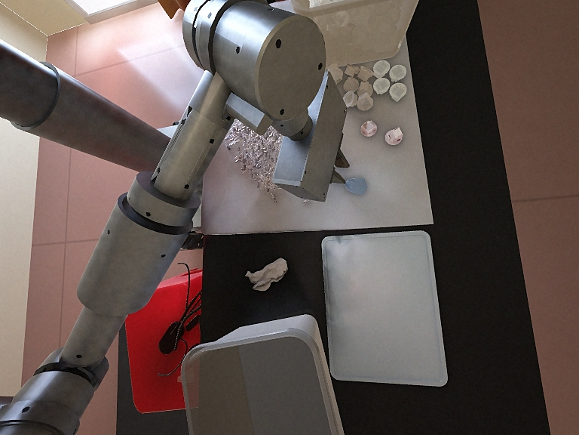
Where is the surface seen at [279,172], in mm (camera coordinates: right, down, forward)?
(-13, -57, 297)

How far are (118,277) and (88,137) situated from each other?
57.2 centimetres

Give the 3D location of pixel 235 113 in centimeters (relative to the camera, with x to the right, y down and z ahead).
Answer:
(-3.5, -6.8, 15.3)

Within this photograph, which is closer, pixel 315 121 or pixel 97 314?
pixel 97 314

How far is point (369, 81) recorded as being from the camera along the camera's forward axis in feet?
1.517

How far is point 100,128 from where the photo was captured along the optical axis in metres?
0.572

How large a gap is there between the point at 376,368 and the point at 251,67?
0.476 meters

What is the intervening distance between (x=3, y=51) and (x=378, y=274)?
2.549 feet

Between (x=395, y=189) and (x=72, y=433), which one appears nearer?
(x=72, y=433)

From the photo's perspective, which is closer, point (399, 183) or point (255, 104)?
point (255, 104)

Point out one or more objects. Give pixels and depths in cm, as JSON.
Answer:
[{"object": "white tray", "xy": [363, 285], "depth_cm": 42.5}, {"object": "crumpled tissue", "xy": [277, 273], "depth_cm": 44.8}, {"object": "small blue scrap", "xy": [355, 186], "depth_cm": 43.6}]

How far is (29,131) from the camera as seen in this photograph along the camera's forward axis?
0.495 m

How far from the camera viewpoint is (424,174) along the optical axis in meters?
0.420

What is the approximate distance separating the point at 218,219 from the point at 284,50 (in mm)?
414

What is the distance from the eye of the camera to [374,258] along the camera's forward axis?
1.398 feet

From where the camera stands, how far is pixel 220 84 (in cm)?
15.3

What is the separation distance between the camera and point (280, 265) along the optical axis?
448 millimetres

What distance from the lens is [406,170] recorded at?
1.404 feet
